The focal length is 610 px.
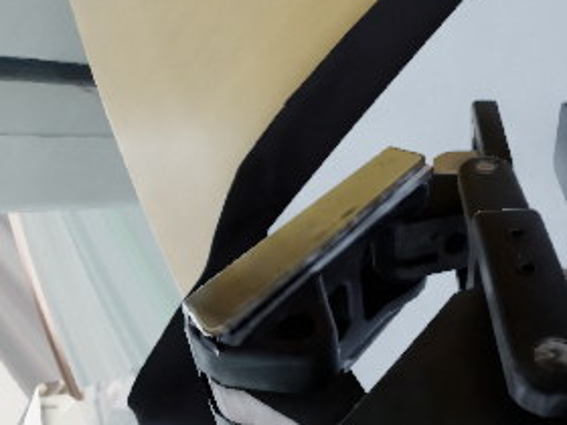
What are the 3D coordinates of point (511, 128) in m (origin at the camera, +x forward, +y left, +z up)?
(0.204, -0.081, 0.030)

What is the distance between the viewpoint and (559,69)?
7.45 inches

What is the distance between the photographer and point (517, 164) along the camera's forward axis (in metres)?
0.204

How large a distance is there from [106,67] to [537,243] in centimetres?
41.7

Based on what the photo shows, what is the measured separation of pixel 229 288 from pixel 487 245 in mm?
40

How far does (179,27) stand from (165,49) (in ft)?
0.065

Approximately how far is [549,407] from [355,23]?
0.240 meters

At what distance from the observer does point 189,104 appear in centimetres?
37.3

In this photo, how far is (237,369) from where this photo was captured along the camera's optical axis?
0.087 meters

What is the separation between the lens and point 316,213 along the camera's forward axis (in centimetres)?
10.5

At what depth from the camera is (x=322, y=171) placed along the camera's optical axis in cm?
26.9

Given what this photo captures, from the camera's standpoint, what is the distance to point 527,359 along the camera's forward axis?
0.232 feet

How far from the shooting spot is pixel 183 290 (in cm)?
38.9

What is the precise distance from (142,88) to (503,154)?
1.072ft

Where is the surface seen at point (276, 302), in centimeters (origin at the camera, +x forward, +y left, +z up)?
(9.3, 0.1, -1.4)

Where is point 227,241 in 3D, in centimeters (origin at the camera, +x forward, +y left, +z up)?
(29.9, 2.7, -1.4)

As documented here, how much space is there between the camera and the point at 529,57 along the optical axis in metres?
0.197
